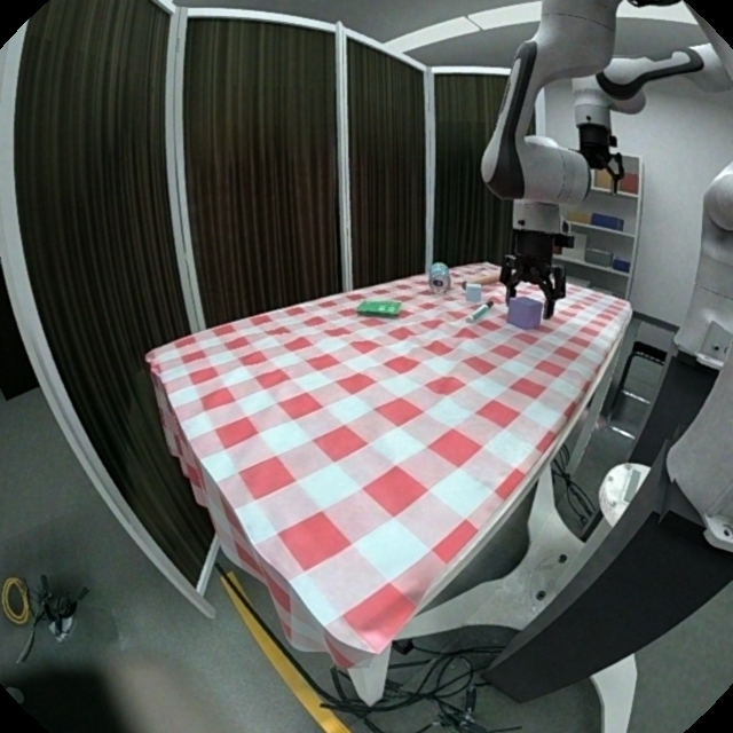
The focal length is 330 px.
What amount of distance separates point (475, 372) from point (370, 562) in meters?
0.30

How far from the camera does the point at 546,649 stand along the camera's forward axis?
13.90 inches

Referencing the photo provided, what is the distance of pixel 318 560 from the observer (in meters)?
0.21

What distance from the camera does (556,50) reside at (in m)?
0.24

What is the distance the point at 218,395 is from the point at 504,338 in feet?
1.54

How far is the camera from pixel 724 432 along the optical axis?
0.533ft

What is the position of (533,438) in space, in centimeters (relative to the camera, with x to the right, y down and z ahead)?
(17.8, 7.6, 32.0)

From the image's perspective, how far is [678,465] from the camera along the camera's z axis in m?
0.21

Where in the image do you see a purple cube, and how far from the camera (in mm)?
(527, 318), 579 mm

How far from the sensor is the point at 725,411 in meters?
0.17

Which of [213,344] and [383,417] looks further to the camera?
[213,344]

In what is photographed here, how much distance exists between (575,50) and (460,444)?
20.42 inches

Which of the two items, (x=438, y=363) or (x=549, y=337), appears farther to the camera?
(x=549, y=337)

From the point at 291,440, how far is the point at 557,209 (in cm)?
56.4

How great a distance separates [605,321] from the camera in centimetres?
64.8

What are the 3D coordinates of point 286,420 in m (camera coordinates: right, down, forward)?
(-0.087, 0.060, 0.357)

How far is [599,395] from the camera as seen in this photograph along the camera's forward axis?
0.98m
